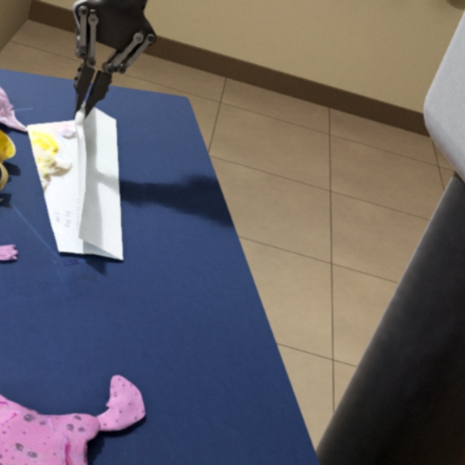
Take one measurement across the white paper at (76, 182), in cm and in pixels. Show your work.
Real span ≈ 9.1 cm
Edge pixels: (41, 184), (118, 180)
Apparent span = √((118 − 41)² + (184 − 180)²) = 77 px
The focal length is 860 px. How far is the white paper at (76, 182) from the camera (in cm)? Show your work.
Depth = focal length × real span ÷ apparent span = 860 × 9.1 ÷ 77 = 101.6 cm
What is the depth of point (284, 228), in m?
2.456
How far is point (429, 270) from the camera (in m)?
0.684
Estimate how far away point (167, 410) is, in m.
0.722
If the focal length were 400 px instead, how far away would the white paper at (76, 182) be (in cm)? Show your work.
Depth = focal length × real span ÷ apparent span = 400 × 9.1 ÷ 77 = 47.3 cm
